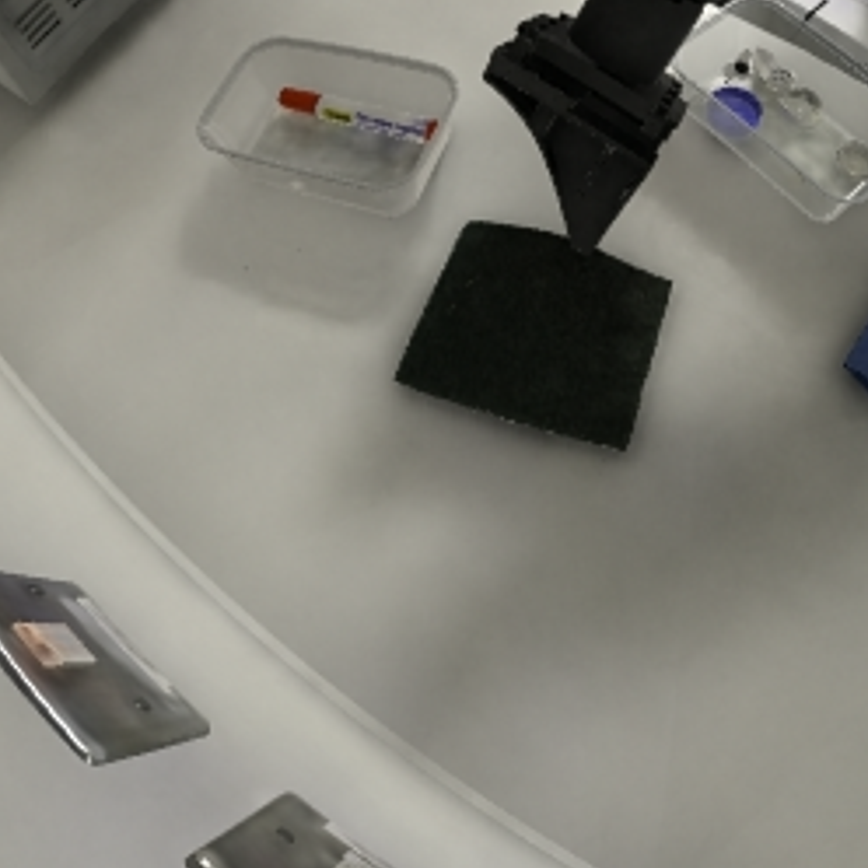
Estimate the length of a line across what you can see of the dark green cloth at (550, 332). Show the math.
Actual size: about 14.4 cm
Edges: (431, 294), (650, 364)
Size in pixels = sqrt((650 - 431)^2 + (364 - 294)^2) = 230 px
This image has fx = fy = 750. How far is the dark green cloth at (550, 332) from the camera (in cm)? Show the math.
Depth = focal length * actual size / size in pixels = 750 * 14.4 / 230 = 47.0 cm
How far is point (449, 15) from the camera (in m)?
0.565
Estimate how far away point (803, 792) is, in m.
0.365
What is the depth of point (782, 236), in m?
0.488
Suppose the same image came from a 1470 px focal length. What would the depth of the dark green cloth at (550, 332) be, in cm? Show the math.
Depth = focal length * actual size / size in pixels = 1470 * 14.4 / 230 = 92.0 cm
